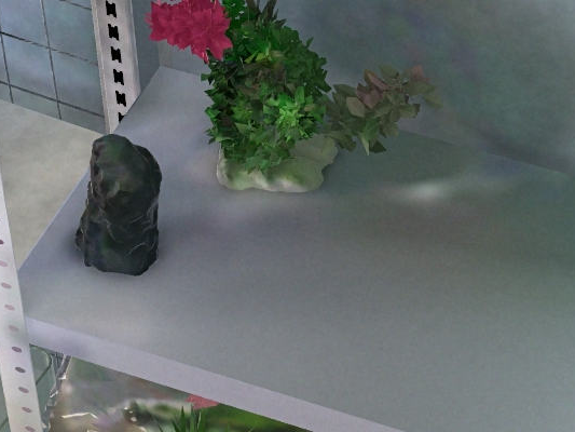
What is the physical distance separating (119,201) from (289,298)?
0.15 metres

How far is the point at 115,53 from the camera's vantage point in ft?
6.37

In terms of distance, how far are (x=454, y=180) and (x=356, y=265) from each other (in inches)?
4.71

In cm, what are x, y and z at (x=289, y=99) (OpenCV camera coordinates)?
(0.2, -8.7, 177.0)

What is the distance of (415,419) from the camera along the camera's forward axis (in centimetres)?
168.6

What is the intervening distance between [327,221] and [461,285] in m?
0.12

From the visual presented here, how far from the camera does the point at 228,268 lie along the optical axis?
5.900 feet

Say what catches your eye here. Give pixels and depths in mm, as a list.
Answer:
- green plastic plant (256, 75): 1771 mm
- dark rock ornament (125, 204): 1737 mm

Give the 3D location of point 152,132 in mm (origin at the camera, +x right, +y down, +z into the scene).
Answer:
(-109, -68, 1909)

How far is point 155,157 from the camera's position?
1.89 meters

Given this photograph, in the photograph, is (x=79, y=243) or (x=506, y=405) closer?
(x=506, y=405)

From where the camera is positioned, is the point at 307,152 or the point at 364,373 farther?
the point at 307,152

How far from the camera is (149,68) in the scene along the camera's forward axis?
1948mm

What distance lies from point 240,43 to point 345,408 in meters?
0.29

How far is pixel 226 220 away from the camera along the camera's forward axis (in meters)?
1.83

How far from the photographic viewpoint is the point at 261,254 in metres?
1.81

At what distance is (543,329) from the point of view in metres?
1.74
